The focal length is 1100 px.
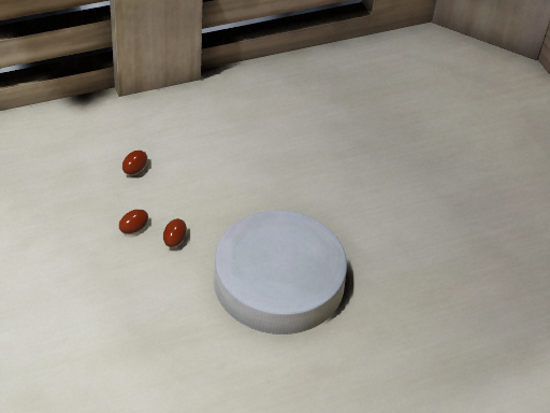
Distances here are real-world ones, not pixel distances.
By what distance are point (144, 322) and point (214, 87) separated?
0.340ft

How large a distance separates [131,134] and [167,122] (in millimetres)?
14

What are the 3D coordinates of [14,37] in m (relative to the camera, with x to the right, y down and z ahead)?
(-0.084, -0.055, 0.354)

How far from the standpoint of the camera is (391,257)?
13.53 inches

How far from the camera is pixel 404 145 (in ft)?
1.236

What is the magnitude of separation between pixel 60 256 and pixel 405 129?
0.128 metres

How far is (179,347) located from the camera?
12.45 inches

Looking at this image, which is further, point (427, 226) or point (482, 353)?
point (427, 226)

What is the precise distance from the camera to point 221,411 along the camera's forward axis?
0.303 meters

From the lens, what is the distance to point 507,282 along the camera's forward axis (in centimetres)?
34.0

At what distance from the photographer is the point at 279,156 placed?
0.370 metres

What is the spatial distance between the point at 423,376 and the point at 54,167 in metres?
0.138

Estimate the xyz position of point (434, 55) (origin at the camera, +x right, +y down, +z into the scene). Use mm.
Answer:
(60, -56, 410)

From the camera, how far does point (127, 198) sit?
1.157 feet

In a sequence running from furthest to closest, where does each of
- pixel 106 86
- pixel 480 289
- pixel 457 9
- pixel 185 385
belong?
pixel 457 9, pixel 106 86, pixel 480 289, pixel 185 385

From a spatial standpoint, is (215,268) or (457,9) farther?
(457,9)

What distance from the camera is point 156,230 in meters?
0.345
